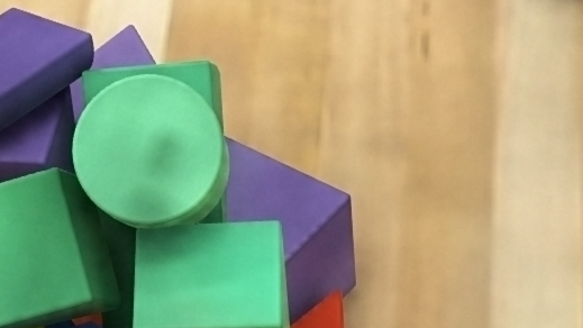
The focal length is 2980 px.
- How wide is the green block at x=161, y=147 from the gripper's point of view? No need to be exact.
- 4 centimeters.
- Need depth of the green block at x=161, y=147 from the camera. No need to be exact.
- 74 centimeters.
